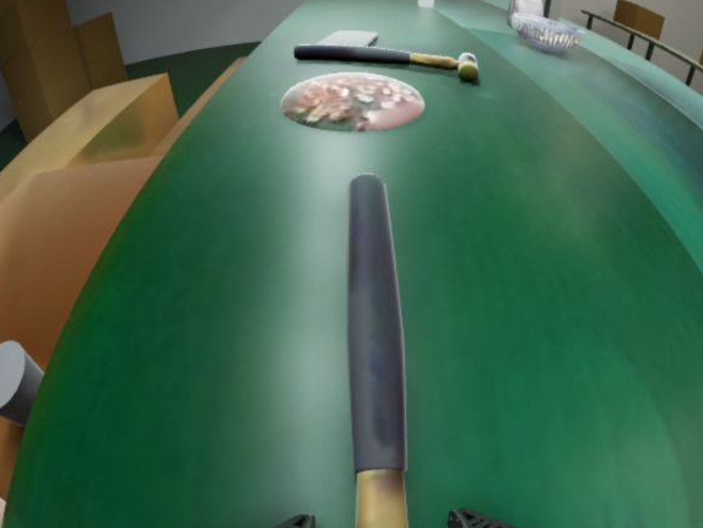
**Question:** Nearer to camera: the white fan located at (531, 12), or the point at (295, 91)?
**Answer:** The point at (295, 91).

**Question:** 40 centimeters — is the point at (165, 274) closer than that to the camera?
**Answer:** Yes.

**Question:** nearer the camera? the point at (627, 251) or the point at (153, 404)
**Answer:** The point at (153, 404).

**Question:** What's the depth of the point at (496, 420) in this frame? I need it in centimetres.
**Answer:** 12.0 centimeters.

